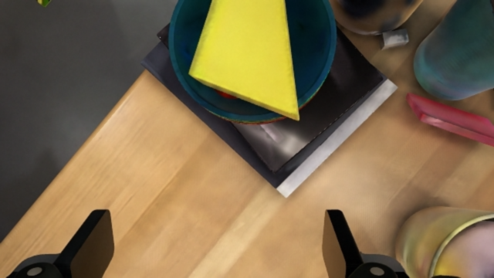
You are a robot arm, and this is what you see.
The lateral offset of the point at (296, 5) from the gripper fingertips is fifty millimetres to the right.
The TCP must translate sideways to align with the yellow wedge block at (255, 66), by seventeen millimetres to the right.
In the pointing direction, the distance still to close between the jaws and the yellow wedge block is one hundred millimetres.
The jaws are nearer to one of the point at (476, 194) and the point at (311, 211), namely the point at (311, 211).
